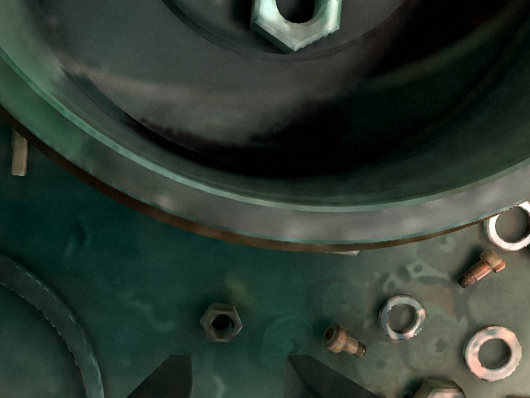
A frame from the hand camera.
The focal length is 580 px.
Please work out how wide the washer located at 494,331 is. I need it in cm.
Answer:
Approximately 1.4 cm
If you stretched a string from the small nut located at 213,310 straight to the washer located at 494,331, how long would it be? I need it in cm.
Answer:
Approximately 6.9 cm
